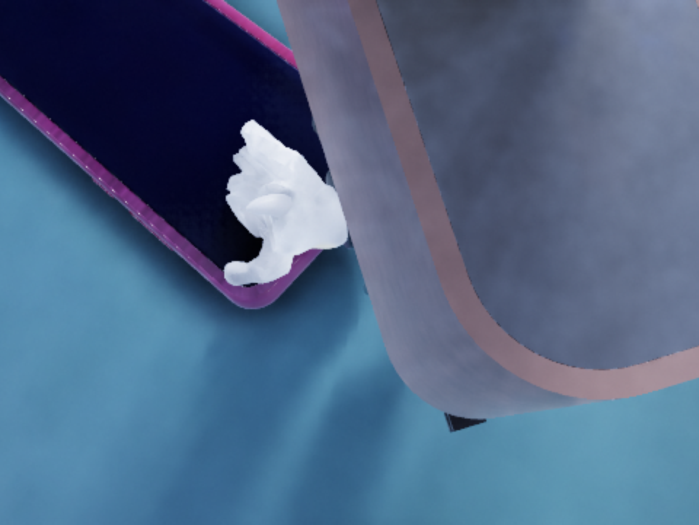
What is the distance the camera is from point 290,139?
13.12 inches

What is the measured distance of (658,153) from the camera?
12.9 centimetres

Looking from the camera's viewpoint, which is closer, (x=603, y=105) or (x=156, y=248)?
(x=603, y=105)

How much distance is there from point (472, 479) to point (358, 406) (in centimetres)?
4.1

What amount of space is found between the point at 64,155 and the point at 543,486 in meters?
0.201

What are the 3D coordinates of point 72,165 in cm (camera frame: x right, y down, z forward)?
(-10.0, -3.5, 35.4)

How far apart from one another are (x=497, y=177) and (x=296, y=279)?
0.204 metres

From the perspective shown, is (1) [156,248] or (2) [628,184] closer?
(2) [628,184]

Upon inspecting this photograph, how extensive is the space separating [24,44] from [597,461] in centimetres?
24.8

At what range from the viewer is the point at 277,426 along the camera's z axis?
31.0cm

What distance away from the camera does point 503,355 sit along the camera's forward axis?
12.2 centimetres

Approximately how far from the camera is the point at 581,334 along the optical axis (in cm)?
12.3

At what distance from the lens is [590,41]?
132 millimetres

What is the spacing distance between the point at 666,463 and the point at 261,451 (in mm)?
120

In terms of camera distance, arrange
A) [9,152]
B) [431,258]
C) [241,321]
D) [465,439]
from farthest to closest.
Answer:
[9,152] → [241,321] → [465,439] → [431,258]

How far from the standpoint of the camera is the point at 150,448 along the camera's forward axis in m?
0.313

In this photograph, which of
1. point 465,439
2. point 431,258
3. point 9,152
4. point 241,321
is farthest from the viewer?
point 9,152

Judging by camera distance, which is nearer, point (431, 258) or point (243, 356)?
point (431, 258)

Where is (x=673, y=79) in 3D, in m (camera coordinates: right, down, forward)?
(0.042, -0.024, 0.131)

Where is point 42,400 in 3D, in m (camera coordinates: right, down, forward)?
(-0.101, 0.045, 0.323)

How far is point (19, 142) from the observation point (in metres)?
0.361

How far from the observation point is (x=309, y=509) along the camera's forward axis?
0.299 meters
